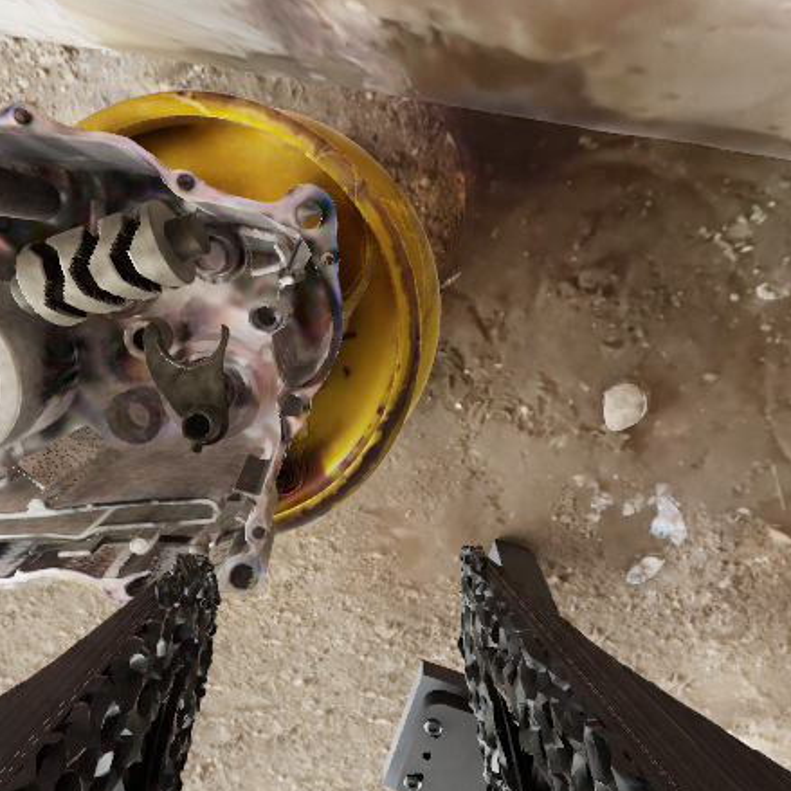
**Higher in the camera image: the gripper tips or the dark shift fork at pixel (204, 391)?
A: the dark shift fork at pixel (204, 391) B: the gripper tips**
A

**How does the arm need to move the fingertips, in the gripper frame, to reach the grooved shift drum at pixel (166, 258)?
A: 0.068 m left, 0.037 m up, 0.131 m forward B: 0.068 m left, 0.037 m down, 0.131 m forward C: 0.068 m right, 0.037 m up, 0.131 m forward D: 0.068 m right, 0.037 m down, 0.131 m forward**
A

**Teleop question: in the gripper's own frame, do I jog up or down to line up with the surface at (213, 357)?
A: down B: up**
A

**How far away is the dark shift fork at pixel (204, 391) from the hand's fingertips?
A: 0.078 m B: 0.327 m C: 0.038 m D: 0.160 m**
D

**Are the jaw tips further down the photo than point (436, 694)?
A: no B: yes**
A

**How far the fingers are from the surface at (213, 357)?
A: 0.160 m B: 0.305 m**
A

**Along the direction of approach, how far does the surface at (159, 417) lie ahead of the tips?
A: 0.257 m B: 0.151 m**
B

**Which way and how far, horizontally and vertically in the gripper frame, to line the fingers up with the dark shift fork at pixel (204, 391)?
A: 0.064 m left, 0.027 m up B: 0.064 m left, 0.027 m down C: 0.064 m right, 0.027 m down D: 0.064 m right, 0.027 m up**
B

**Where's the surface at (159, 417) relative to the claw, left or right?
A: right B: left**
B

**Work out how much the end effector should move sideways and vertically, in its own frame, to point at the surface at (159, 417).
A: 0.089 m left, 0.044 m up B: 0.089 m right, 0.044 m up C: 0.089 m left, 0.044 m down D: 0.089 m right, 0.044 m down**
C

